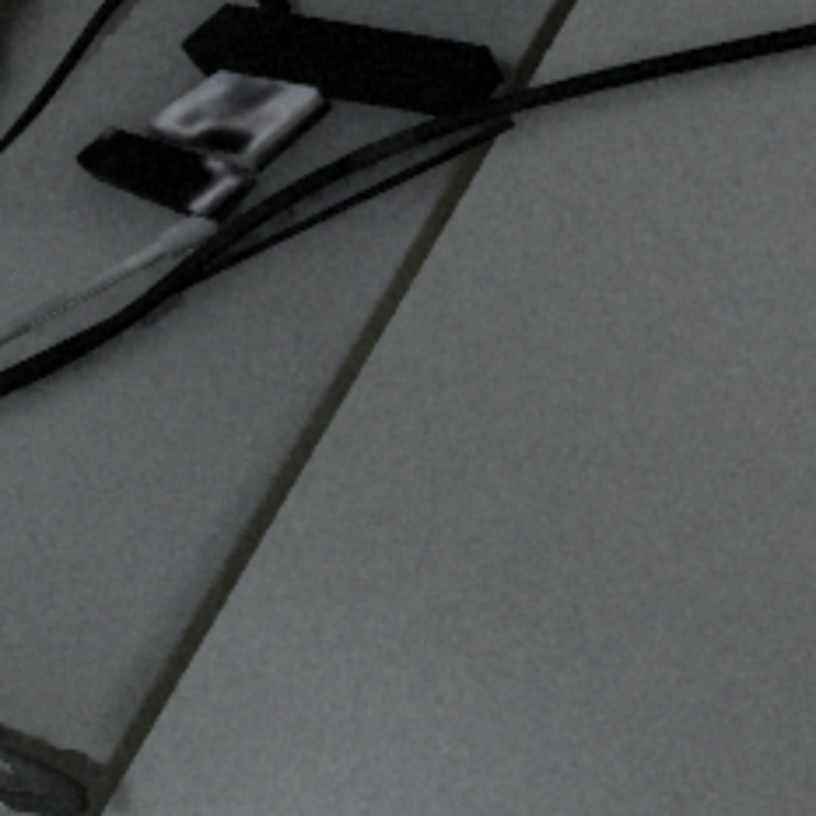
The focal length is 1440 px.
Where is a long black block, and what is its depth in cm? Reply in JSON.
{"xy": [408, 57], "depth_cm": 41.1}
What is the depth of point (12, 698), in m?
0.401
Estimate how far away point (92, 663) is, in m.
0.396
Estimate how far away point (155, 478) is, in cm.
41.1
